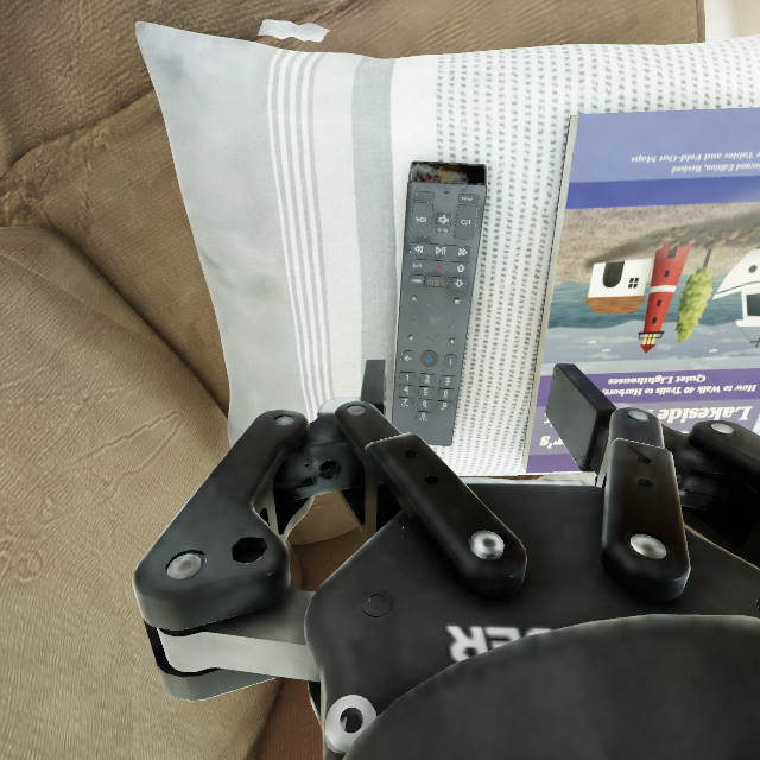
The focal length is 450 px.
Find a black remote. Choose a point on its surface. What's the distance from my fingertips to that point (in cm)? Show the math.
Where the fingertips would meet: at (464, 380), depth: about 17.0 cm
Black remote: at (429, 334), depth: about 28.3 cm
Ahead = object depth - fingertip depth = 28.3 - 17.0 = 11.3 cm
Right of the fingertips: about -0.1 cm
Down from the fingertips: about -2.9 cm
Distance = sqrt(ahead^2 + right^2 + down^2) = sqrt(11.3^2 + (-0.1)^2 + (-2.9)^2) = 11.7 cm
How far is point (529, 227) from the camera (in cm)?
26.7
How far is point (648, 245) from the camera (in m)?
0.26
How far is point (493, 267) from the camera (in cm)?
27.7
